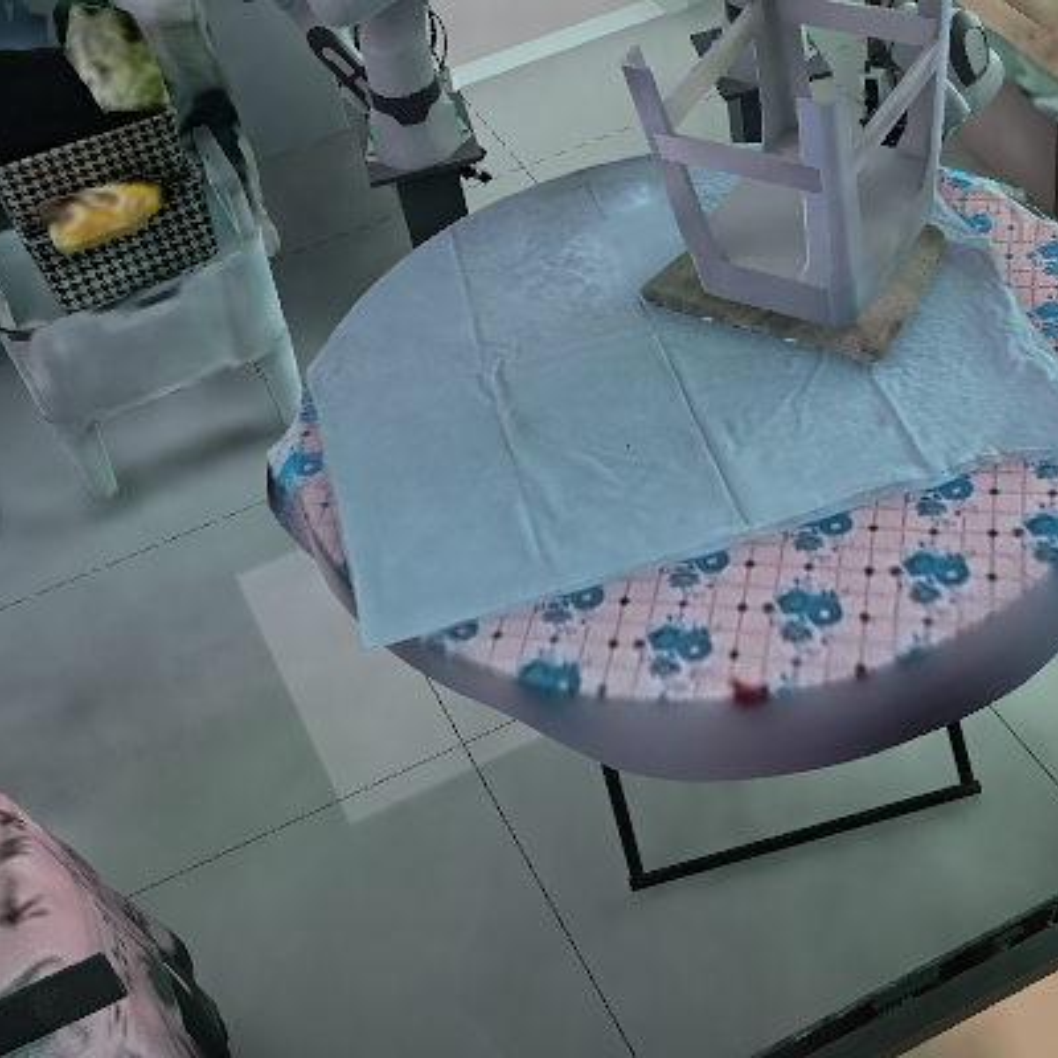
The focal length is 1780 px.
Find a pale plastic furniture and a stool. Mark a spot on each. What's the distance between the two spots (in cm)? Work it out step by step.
Pale plastic furniture: pixel (75, 363), depth ≈ 338.6 cm
Stool: pixel (823, 191), depth ≈ 229.6 cm
Difference in the image plane ≈ 133.2 cm
Depth difference = 338.6 - 229.6 = 109.0 cm
Straight-line distance = √(difference in the image plane² + depth difference²) = √(133.2² + 109.0²) = 172.1 cm
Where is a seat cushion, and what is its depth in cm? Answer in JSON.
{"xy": [686, 294], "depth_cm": 262.4}
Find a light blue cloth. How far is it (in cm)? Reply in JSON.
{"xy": [564, 390], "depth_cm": 254.8}
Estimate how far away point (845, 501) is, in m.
2.319
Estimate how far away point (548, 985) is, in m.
2.702
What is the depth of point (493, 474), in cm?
243.6
